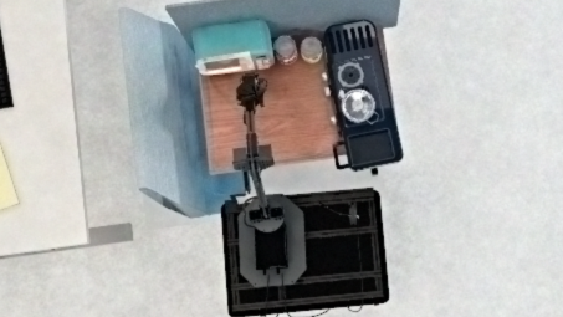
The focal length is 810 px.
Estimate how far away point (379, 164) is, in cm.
245.5
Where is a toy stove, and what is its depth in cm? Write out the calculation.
Position in the image: (363, 51)
Opposite edges: (342, 22), (371, 168)
Size in pixels = √((371 - 342)² + (168 - 22)²) = 149 px
Real size ≈ 46.7 cm
Depth = focal length · real size / size in pixels = 810 · 46.7 / 149 = 253.9 cm
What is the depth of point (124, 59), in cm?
238.0
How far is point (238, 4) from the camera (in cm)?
226.1
